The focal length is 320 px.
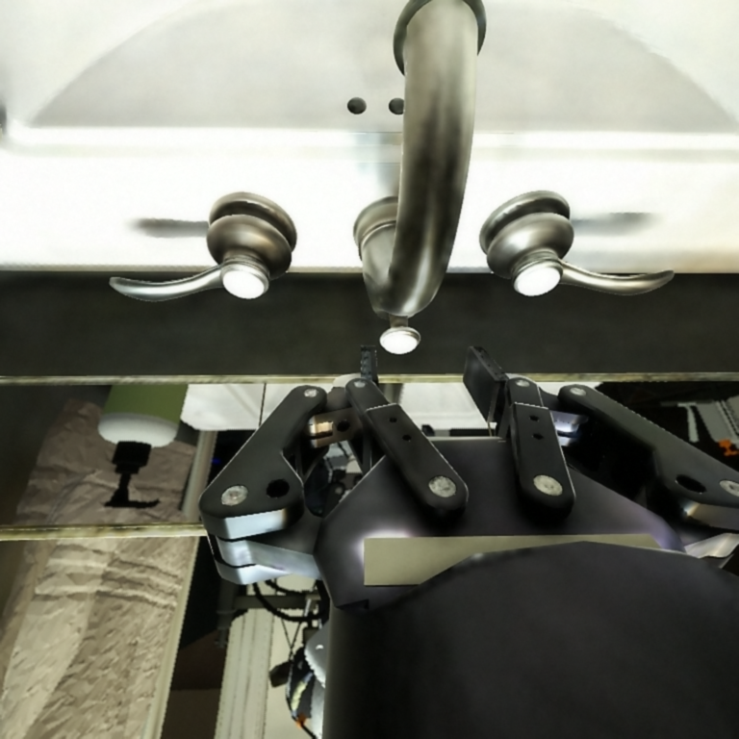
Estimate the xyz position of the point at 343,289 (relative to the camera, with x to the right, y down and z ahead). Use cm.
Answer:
(-2.4, -7.2, 28.9)

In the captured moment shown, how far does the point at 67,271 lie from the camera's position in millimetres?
288

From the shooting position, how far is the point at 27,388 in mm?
223

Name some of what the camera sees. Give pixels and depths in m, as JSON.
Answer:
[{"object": "white-capped metal knob", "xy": [399, 334], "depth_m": 0.211}, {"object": "faucet handle", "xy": [238, 269], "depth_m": 0.215}]

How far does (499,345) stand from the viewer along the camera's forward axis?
0.883 ft

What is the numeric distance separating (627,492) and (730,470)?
26 mm

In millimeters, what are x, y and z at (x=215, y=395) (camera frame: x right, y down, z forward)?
(-107, 18, 224)

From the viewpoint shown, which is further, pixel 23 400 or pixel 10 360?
pixel 10 360

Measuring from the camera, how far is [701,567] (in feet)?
0.132

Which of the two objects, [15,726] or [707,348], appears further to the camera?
[707,348]

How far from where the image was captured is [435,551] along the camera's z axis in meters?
0.067

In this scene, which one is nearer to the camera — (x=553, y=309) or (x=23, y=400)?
(x=23, y=400)

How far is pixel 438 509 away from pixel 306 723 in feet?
0.584

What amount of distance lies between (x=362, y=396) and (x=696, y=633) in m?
0.092

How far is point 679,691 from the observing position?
0.096 feet

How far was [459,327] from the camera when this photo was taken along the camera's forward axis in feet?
0.904

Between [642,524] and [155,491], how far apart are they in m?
0.231

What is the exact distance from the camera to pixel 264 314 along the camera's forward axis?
27.5cm
